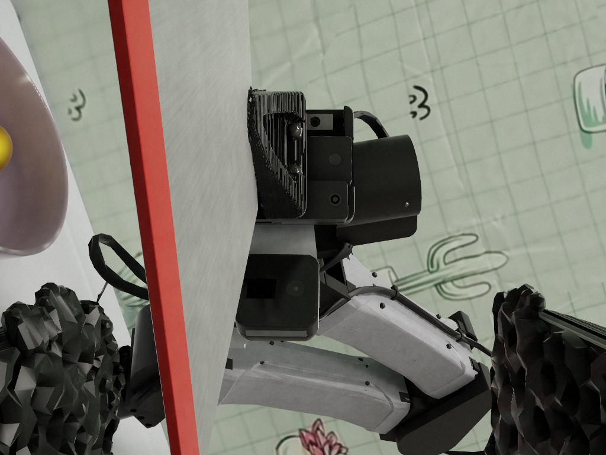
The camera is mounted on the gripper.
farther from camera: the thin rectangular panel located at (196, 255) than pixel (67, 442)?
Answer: Yep
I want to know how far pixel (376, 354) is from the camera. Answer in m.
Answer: 0.547 meters
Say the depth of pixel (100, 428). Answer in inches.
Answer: 2.7 inches
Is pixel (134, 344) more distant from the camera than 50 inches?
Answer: Nope
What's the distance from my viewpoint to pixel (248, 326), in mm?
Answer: 309 millimeters
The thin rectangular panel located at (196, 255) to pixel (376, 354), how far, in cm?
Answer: 41.8 centimeters
